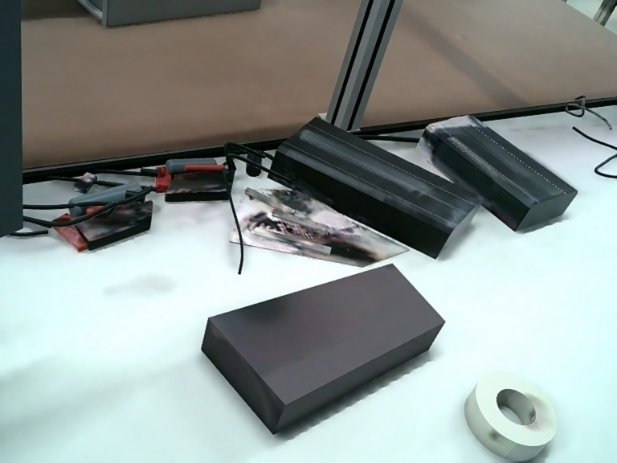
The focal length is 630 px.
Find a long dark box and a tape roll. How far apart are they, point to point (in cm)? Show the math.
Long dark box: pixel (324, 322), depth ≈ 65.7 cm
Tape roll: pixel (519, 401), depth ≈ 68.9 cm
Difference in the image plane ≈ 23.1 cm
Depth difference = 68.9 - 65.7 = 3.2 cm
Distance = √(difference in the image plane² + depth difference²) = √(23.1² + 3.2²) = 23.3 cm
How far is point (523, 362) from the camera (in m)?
0.76
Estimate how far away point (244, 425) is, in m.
0.60
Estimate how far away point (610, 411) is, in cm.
73.8
